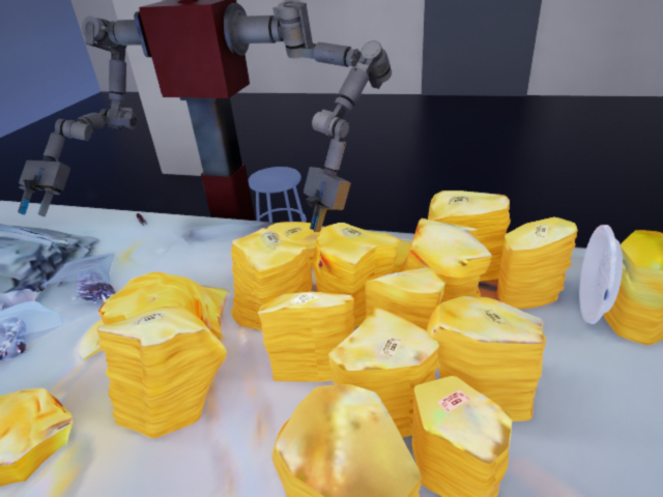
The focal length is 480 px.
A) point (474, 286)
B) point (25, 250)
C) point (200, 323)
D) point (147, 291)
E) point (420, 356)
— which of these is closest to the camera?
point (420, 356)

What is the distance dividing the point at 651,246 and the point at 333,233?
728 mm

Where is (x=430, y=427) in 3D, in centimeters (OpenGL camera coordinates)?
(16.4, -29.6, -79.2)

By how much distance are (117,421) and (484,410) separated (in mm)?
764

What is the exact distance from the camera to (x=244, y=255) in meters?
1.171

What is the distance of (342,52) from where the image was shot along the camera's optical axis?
57.16 inches

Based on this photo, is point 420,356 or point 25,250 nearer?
point 420,356

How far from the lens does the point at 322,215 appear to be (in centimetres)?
143.0

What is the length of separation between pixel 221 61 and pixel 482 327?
3.897 feet

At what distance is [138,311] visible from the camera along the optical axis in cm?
114.3

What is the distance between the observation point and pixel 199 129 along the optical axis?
1753mm

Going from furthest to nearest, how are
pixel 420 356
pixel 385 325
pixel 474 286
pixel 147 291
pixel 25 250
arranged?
pixel 25 250 → pixel 147 291 → pixel 474 286 → pixel 385 325 → pixel 420 356

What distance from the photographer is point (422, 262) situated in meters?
1.145

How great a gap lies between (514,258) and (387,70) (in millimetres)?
683

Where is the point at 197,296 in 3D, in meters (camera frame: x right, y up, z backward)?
(-0.352, -0.126, -1.255)

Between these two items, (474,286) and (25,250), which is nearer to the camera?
(474,286)

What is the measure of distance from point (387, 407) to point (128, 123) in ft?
4.753

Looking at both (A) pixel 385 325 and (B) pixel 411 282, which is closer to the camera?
(A) pixel 385 325

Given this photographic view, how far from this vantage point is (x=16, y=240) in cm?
152.5

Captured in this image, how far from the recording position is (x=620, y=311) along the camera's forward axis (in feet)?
3.704

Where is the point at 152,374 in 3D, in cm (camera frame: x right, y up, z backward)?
(-35.4, -24.9, -94.7)

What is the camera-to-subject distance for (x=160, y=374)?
95.1 cm

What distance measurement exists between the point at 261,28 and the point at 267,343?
1.016 metres
